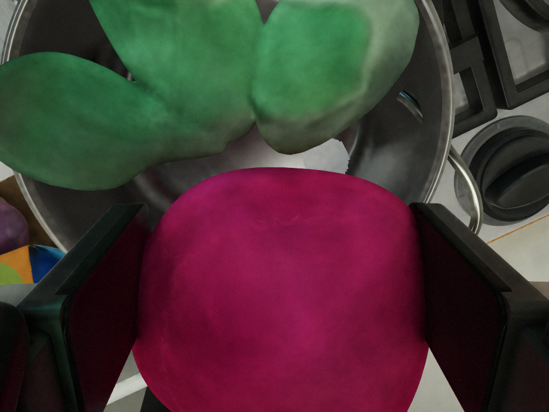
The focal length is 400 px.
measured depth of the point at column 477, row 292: 2 inches
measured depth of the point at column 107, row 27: 3 inches
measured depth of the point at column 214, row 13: 3 inches
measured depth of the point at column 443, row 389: 41 inches
